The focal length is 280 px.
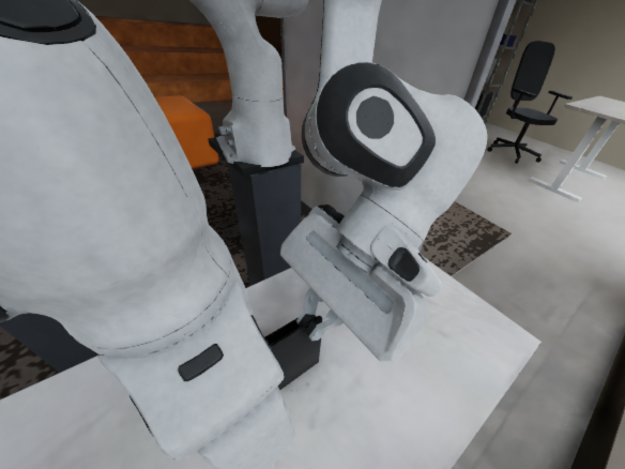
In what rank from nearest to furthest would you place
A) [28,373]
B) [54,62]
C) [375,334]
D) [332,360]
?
1. [54,62]
2. [375,334]
3. [332,360]
4. [28,373]

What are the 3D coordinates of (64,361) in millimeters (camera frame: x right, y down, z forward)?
(-537, 286, 678)

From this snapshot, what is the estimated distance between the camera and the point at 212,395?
0.14 meters

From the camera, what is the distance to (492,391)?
0.36m

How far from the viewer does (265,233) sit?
2.683ft

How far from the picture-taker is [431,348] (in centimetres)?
41.4

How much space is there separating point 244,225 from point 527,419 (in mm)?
1321

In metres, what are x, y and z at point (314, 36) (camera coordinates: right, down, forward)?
(0.026, -0.816, 1.235)

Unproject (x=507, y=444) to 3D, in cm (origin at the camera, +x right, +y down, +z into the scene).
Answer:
(74.2, 79.6, 89.0)

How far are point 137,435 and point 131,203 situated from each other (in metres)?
0.36

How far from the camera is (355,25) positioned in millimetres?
322

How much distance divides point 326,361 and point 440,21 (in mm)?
939

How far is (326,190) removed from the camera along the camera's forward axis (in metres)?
1.53

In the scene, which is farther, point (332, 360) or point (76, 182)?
point (332, 360)

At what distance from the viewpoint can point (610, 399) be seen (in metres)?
0.97

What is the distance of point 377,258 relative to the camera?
0.864ft

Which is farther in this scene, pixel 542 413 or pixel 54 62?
pixel 542 413

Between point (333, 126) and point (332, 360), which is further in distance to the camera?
point (332, 360)

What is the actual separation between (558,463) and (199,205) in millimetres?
1461

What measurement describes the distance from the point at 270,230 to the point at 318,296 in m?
0.52

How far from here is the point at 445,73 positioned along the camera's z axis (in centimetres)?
81.0

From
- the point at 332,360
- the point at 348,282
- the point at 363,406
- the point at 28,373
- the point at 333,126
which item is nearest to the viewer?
the point at 333,126

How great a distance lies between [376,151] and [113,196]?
187 mm
